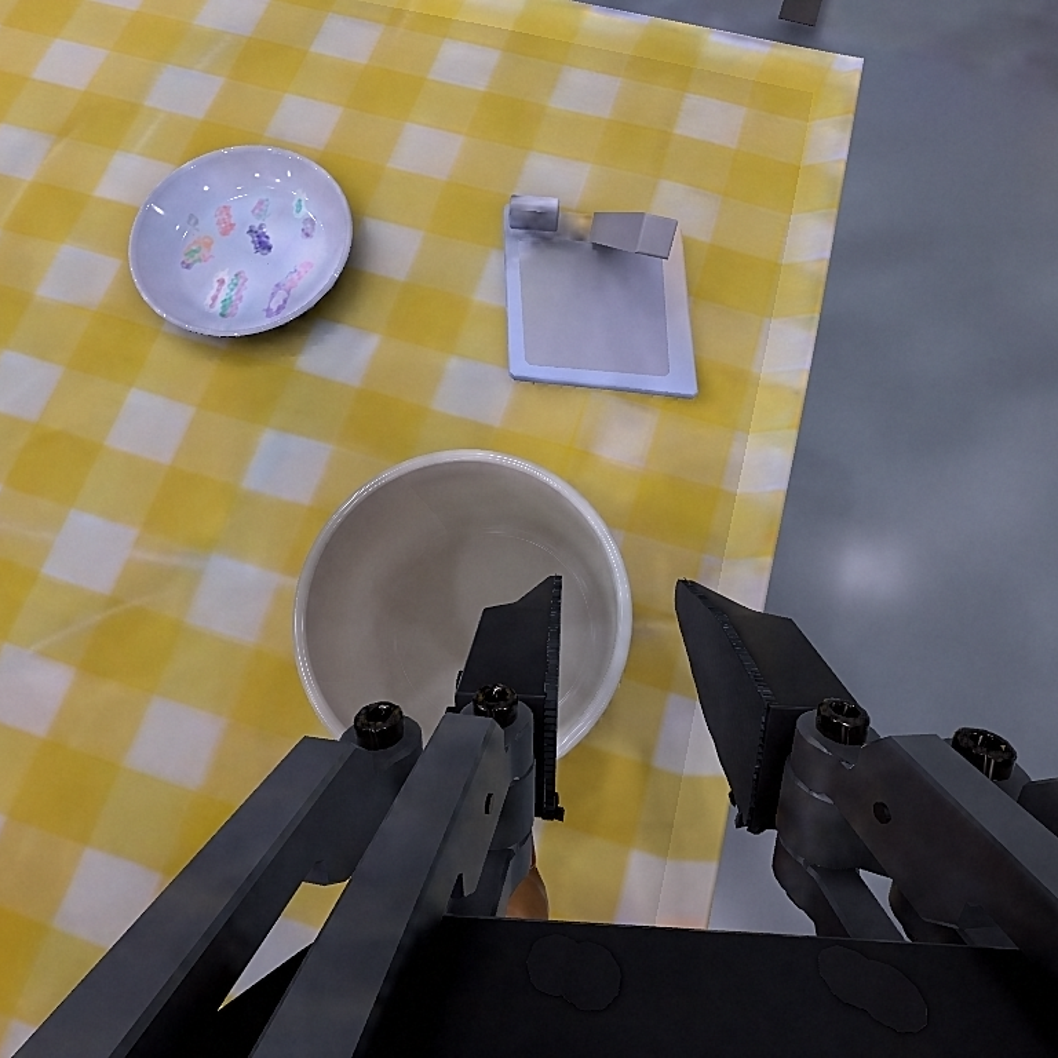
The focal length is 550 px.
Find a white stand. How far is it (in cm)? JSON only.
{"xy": [628, 314], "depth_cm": 23.4}
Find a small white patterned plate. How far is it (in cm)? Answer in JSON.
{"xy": [194, 267], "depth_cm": 24.2}
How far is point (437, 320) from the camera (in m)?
0.239
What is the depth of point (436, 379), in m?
0.232
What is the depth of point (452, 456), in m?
0.132
